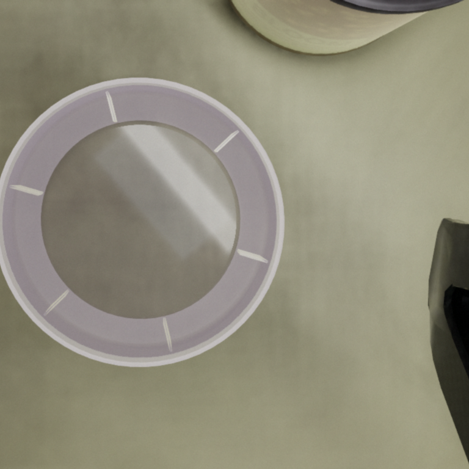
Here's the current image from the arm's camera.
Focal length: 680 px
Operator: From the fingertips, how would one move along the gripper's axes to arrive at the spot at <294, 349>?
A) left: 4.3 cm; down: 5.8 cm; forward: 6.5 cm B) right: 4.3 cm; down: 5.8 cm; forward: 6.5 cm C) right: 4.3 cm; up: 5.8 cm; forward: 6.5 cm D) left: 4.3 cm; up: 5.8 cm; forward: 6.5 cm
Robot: B
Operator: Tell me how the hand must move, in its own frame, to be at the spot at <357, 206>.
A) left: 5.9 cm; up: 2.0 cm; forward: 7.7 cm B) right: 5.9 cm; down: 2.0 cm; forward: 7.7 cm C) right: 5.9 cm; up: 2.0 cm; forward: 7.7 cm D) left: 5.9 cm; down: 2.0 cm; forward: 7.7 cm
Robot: B
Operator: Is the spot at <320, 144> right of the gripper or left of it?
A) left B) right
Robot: B
